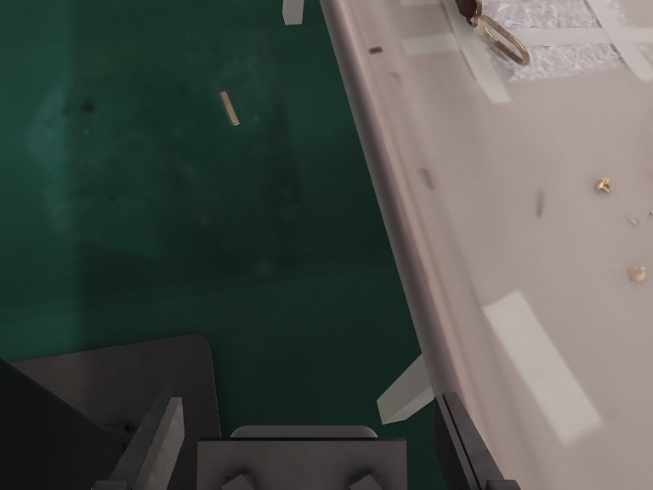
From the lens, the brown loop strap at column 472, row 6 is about 36 cm away.
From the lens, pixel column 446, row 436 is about 15 cm away.
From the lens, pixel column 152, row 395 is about 99 cm away.
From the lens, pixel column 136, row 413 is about 97 cm away.
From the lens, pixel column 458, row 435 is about 15 cm away.
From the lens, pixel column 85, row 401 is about 97 cm away.
